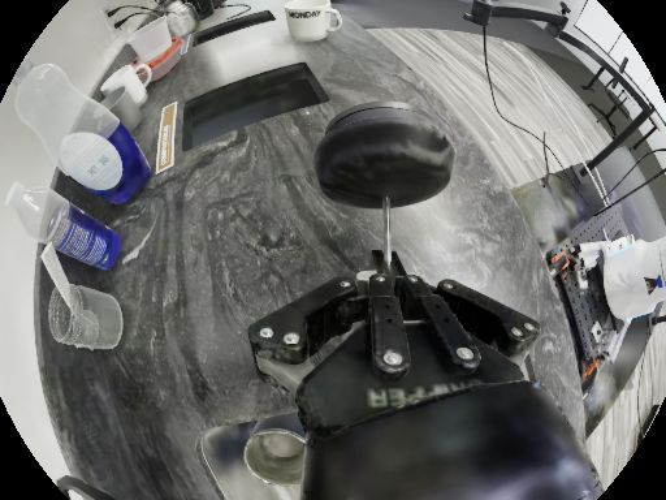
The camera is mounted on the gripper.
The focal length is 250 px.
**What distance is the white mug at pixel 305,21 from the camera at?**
34.8 centimeters

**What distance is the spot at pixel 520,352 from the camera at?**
8.2 centimeters

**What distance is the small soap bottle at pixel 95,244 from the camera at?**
20.9 centimeters

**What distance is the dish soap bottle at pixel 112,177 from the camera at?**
23.6 centimeters

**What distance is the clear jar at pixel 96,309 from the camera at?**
18.3 centimeters

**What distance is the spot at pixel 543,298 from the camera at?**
23.1 centimeters

